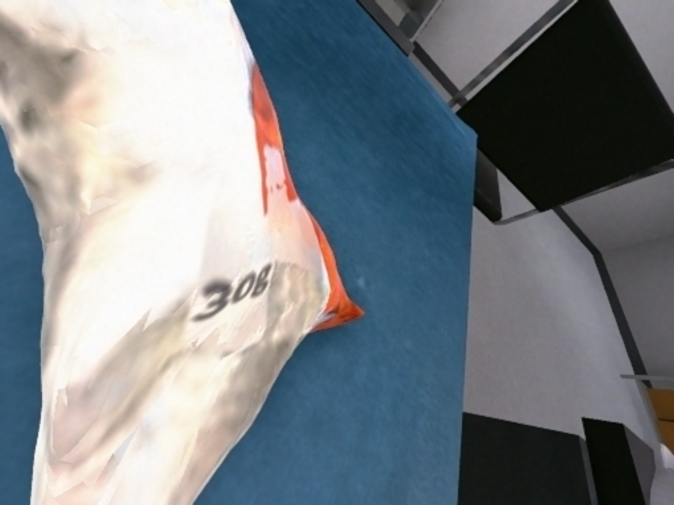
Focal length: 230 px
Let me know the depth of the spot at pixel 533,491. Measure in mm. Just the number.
163
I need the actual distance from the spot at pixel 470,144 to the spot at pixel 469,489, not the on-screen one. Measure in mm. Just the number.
333
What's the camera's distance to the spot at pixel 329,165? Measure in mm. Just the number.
129
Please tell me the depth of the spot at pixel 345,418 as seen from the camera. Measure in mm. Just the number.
84
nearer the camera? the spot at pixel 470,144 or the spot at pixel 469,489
spot at pixel 469,489
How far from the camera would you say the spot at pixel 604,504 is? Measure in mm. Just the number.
144
